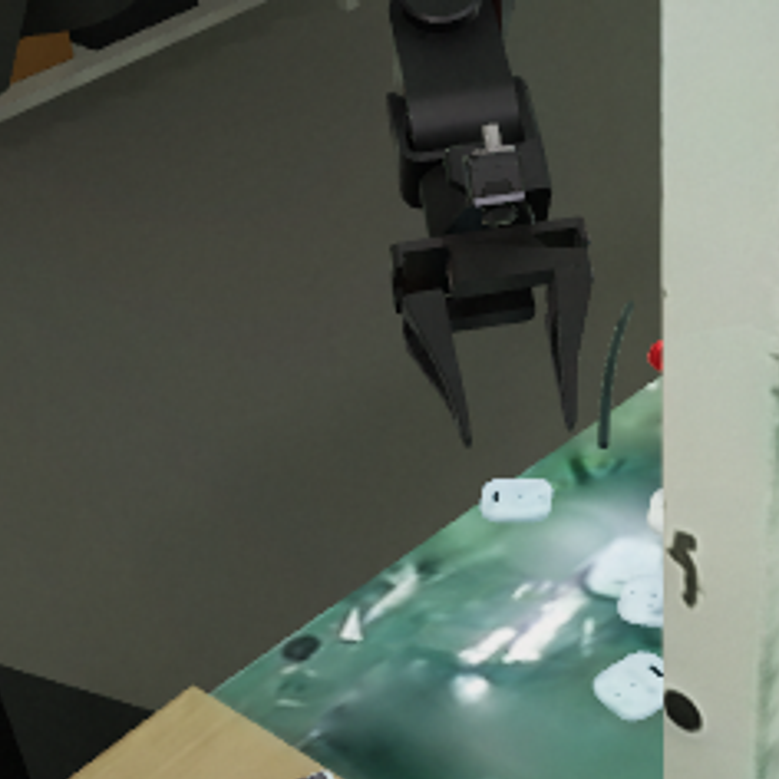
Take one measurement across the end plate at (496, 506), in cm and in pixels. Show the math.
Physical span ≈ 3.5 cm
Edges: (482, 500), (550, 500)
Apparent span = 550 - 482 = 68 px
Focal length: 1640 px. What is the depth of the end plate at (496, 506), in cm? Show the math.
Depth = focal length × physical span / apparent span = 1640 × 3.5 / 68 = 84.4 cm
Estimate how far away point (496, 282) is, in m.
0.83
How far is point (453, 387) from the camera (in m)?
0.83
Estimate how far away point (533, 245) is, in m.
0.84
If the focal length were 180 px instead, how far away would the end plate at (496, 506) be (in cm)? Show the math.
Depth = focal length × physical span / apparent span = 180 × 3.5 / 68 = 9.3 cm
